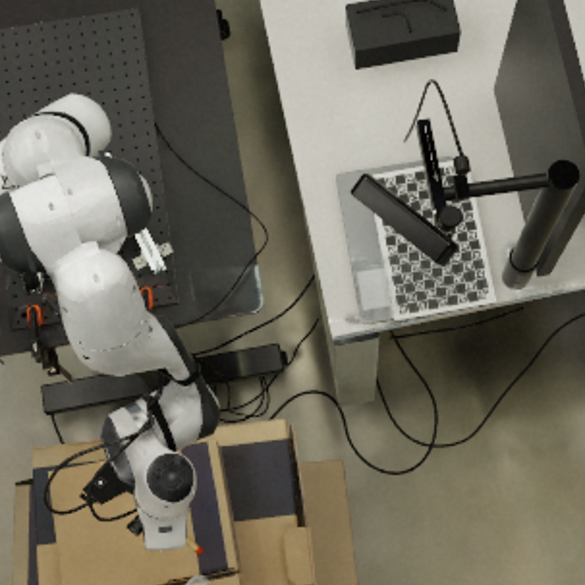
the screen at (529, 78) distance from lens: 202 centimetres
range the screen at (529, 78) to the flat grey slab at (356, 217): 45 centimetres
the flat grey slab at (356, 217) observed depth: 229 centimetres
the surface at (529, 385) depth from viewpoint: 292 centimetres
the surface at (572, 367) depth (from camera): 293 centimetres
